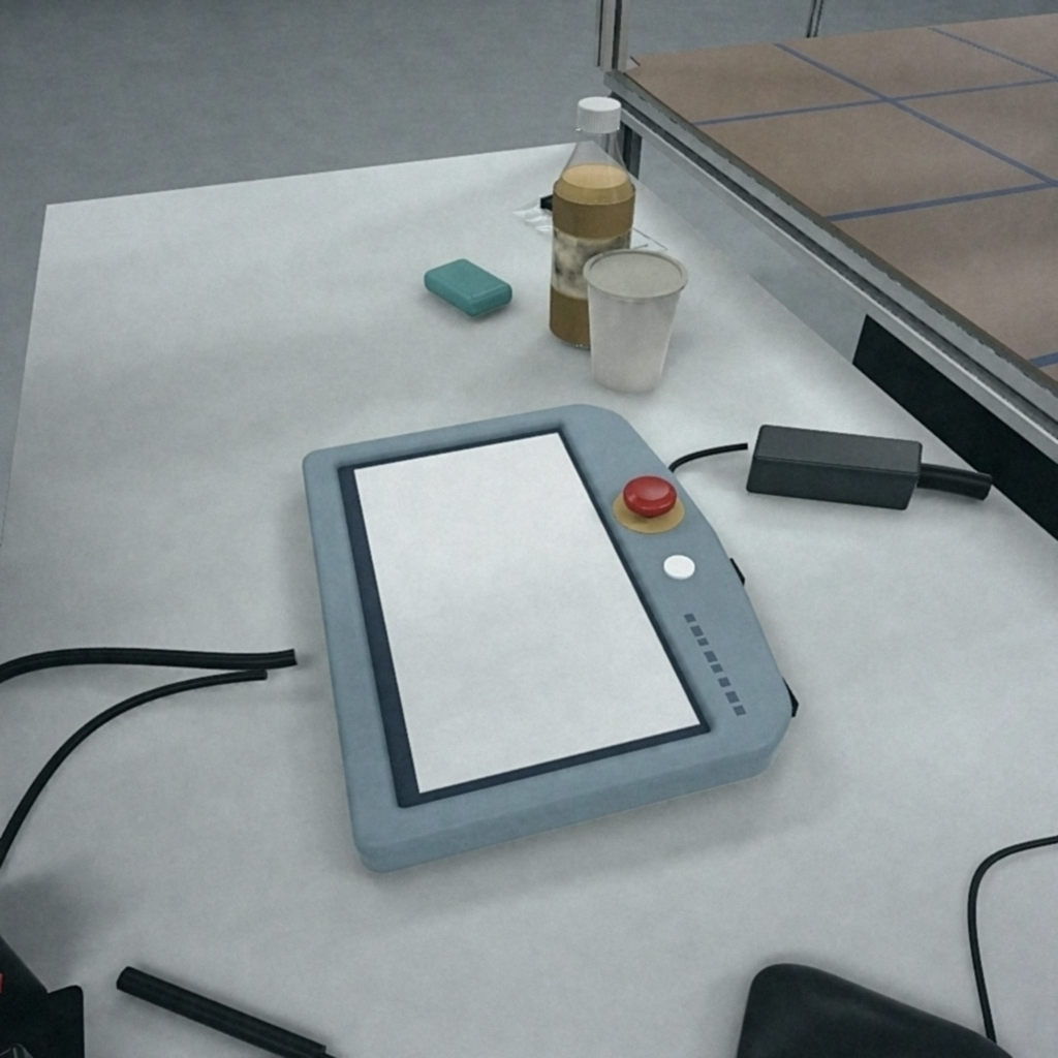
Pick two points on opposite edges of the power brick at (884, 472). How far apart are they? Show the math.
Physical size ≈ 16.0 cm
Opposite edges: (752, 458), (991, 485)
Size in pixels = sqrt((991 - 752)^2 + (485 - 458)^2) = 241 px
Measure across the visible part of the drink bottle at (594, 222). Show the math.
Physical size ≈ 6.2 cm
Opposite edges: (551, 221), (633, 224)
Size in pixels = sqrt((633 - 551)^2 + (224 - 221)^2) = 82 px
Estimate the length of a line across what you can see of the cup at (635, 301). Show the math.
Physical size ≈ 10.8 cm
Opposite edges: (635, 249), (635, 392)
Size in pixels = 392 - 249 = 143 px
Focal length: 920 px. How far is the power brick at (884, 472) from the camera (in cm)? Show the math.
Distance = focal length * physical size / size in pixels = 920 * 16.0 / 241 = 61.1 cm
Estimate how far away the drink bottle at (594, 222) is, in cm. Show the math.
Distance = focal length * physical size / size in pixels = 920 * 6.2 / 82 = 69.6 cm
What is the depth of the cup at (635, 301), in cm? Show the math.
Distance = focal length * physical size / size in pixels = 920 * 10.8 / 143 = 69.5 cm
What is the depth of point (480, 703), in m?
0.462
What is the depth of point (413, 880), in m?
0.418
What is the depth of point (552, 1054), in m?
0.365
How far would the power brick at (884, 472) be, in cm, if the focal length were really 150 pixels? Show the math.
Distance = focal length * physical size / size in pixels = 150 * 16.0 / 241 = 10.0 cm
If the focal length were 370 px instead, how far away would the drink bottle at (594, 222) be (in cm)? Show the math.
Distance = focal length * physical size / size in pixels = 370 * 6.2 / 82 = 28.0 cm
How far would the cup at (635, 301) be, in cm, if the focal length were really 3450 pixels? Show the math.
Distance = focal length * physical size / size in pixels = 3450 * 10.8 / 143 = 260.6 cm
